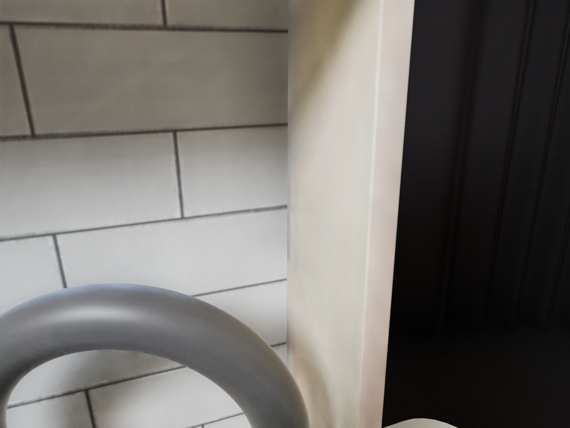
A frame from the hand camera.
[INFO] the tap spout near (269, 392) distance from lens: 5 in
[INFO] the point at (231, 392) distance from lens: 5 in
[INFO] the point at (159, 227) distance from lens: 7 in
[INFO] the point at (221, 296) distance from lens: 7 in
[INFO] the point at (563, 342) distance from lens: 47 in
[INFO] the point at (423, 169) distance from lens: 43 in
